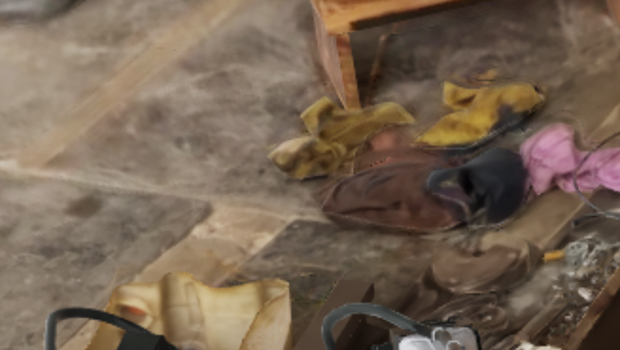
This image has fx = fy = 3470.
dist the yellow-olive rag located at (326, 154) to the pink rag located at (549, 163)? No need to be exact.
1 foot
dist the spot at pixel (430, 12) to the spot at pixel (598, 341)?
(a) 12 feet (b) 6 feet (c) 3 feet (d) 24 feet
c
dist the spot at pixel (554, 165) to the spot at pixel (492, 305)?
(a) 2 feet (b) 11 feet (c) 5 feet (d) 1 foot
d
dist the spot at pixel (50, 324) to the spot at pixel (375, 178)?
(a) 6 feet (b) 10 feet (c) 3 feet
c
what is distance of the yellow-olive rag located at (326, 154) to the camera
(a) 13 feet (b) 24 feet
a
